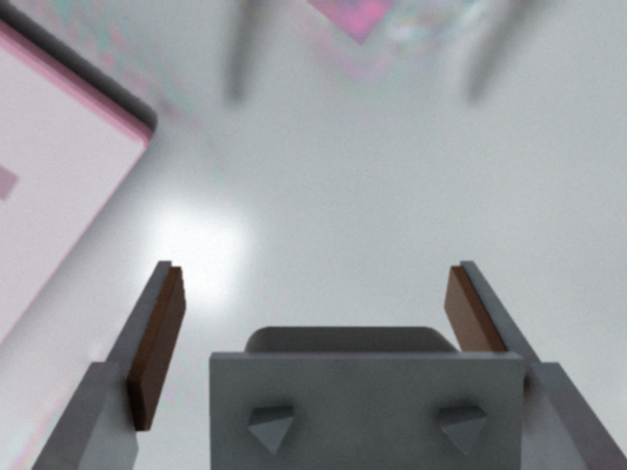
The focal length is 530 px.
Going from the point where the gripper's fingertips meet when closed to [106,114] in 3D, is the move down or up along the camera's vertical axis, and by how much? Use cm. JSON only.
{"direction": "up", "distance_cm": 5.6}

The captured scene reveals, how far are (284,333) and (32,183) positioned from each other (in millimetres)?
167

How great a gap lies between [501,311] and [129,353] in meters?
0.088

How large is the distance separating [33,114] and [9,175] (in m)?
0.027

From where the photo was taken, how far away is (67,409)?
94mm

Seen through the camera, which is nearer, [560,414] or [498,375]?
[498,375]

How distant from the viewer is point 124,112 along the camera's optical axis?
0.610ft

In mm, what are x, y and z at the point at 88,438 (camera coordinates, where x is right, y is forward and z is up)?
(-38, 89, -35)

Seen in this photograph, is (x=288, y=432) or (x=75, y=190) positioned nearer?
(x=288, y=432)

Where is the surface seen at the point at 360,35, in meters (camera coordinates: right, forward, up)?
(0.016, 0.179, 0.067)

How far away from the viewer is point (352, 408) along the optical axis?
46 millimetres

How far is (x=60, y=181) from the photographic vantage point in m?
0.191

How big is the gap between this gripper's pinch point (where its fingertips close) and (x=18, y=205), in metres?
0.121

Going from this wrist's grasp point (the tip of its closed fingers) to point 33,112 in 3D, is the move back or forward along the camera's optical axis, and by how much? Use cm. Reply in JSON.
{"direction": "forward", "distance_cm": 2.4}

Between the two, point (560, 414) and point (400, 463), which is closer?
point (400, 463)

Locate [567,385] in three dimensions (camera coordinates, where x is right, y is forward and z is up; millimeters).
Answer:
(48, 103, -29)

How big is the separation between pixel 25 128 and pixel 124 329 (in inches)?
3.94

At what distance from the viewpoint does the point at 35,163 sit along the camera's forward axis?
0.187 m

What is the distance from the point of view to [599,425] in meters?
0.094

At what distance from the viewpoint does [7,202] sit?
0.194 metres

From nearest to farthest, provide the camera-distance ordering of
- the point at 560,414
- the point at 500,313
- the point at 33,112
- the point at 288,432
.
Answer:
the point at 288,432 < the point at 560,414 < the point at 500,313 < the point at 33,112

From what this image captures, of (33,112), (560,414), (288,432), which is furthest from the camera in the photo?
(33,112)

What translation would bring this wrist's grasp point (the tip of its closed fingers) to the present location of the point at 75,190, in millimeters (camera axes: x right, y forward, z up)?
(-88, 39, 31)

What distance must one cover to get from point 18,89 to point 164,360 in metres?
0.111

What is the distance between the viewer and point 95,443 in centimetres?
9.2

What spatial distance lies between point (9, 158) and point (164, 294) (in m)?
0.096

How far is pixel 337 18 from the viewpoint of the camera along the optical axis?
0.176 meters
